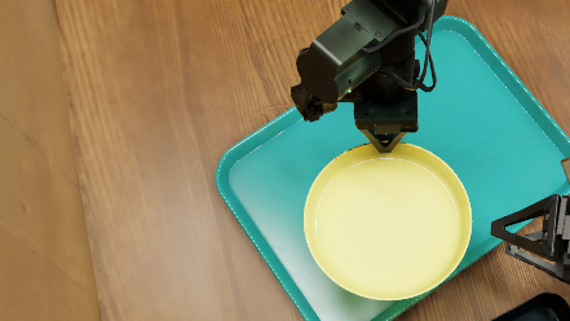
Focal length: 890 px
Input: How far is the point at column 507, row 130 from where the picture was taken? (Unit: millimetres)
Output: 1151mm.
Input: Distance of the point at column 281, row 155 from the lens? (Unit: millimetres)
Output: 1169mm.
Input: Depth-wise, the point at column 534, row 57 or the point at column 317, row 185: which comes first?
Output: The point at column 317, row 185.
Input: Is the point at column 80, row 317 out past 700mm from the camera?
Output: Yes.
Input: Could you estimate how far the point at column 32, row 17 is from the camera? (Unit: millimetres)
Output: 1165mm.
